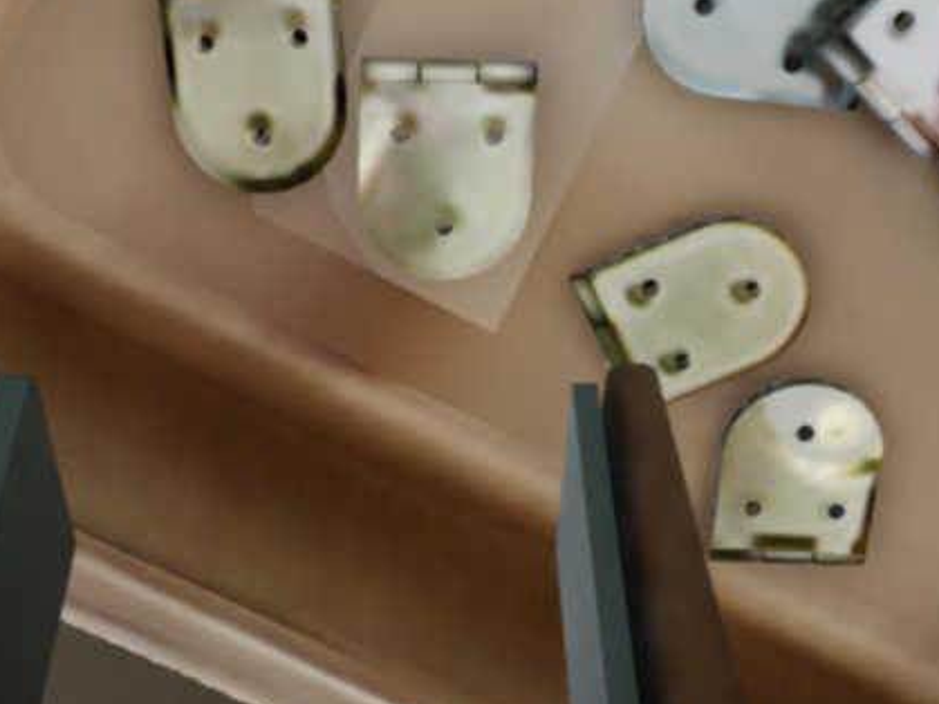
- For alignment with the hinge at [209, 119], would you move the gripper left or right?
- That's left.
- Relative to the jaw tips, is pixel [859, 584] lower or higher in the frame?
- Pixel [859, 584] is lower in the frame.
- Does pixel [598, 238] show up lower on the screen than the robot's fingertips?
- No.
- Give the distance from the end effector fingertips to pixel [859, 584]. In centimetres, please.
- 22.7 cm.
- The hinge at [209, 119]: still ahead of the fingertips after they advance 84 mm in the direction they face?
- yes
